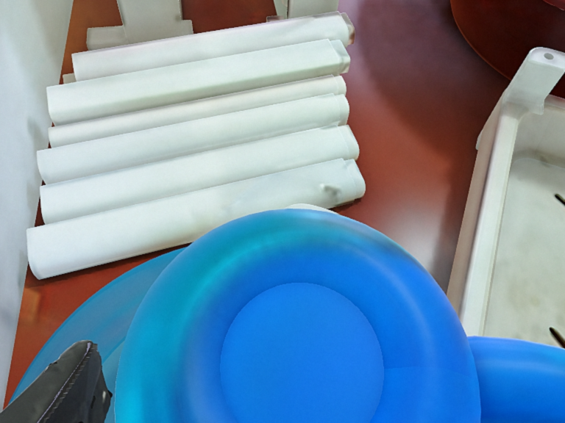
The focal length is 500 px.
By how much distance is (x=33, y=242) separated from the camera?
32.2cm

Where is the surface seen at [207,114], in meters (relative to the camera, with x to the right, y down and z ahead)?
(-0.057, -0.073, 0.378)

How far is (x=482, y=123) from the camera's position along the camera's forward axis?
425 mm

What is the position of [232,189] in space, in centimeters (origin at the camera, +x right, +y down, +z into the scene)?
(-3.5, -1.6, 35.2)

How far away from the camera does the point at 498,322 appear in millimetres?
317

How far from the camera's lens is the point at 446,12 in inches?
19.81

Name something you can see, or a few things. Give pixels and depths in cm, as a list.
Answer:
- white bar [59, 258]: 32.0 cm

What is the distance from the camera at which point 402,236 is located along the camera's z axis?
36.2cm

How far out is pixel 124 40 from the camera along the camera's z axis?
0.431 m

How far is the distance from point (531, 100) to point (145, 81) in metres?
0.282

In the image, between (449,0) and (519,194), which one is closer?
(519,194)

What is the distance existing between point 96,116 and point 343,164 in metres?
0.186

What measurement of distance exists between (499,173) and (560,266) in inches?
3.11

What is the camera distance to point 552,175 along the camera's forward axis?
38.2cm

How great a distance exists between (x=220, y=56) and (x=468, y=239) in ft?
0.775

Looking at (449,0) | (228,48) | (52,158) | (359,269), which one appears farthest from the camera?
(449,0)

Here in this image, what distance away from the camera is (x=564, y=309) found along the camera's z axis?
326mm

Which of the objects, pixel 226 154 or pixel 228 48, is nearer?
pixel 226 154
